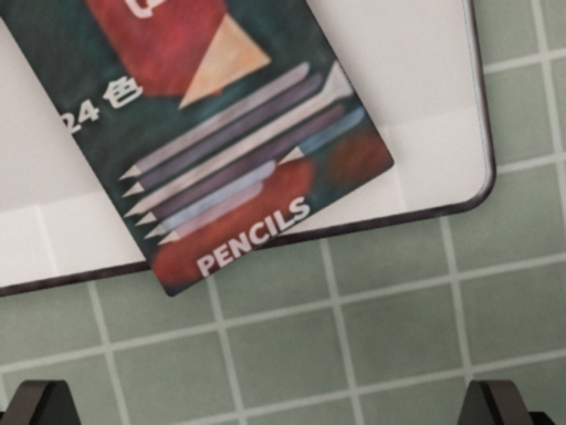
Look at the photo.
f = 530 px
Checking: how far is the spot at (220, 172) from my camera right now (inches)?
7.1 inches.
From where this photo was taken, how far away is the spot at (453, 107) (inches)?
7.5 inches.
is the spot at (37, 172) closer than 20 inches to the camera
Yep.
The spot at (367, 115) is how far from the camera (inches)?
7.0 inches.
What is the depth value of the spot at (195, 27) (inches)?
7.0 inches.
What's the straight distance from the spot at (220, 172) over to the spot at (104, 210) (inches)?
2.0 inches.
